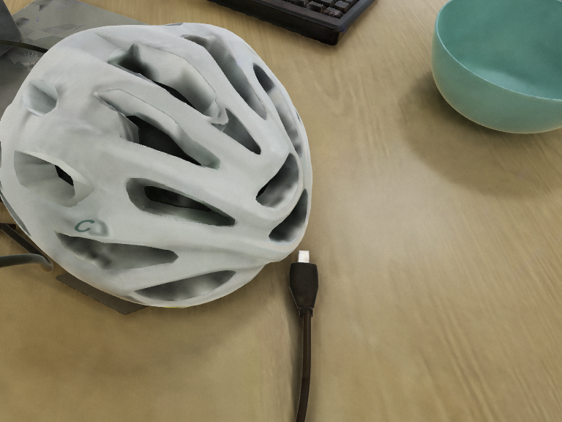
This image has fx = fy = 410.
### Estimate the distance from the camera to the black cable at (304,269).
303 mm.

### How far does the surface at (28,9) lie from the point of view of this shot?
479 mm.

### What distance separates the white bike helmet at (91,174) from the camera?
220 mm.

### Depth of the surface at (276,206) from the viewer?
253 mm.

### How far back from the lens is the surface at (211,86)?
244 mm.

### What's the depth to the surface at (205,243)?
239 mm.

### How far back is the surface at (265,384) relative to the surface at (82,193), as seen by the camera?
43 mm.

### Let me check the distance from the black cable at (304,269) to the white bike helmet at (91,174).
157 mm.

